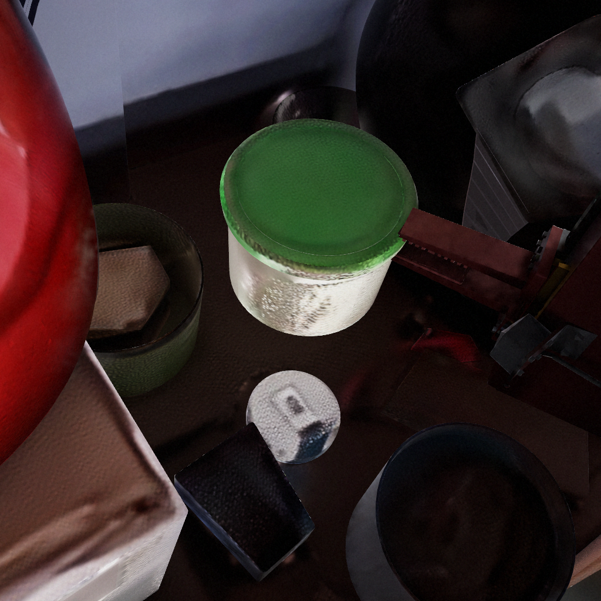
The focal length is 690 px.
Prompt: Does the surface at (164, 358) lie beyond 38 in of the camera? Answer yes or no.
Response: no

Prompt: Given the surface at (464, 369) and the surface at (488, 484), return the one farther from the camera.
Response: the surface at (464, 369)

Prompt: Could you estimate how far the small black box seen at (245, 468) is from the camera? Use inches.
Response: about 16.7 in

